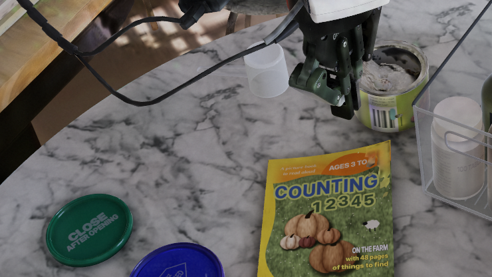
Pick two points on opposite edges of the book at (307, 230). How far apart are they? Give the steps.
True span ≈ 12.9 cm
Edges: (261, 232), (392, 229)
Apparent span = sqrt((392 - 261)^2 + (232 - 229)^2) = 131 px
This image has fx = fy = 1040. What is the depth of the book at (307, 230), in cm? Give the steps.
Distance = focal length * true span / apparent span = 1040 * 12.9 / 131 = 102.4 cm
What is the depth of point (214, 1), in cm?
85.3
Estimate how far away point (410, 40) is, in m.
1.221
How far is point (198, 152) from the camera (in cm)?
111.8
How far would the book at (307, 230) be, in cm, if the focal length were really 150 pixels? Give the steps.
Distance = focal length * true span / apparent span = 150 * 12.9 / 131 = 14.8 cm
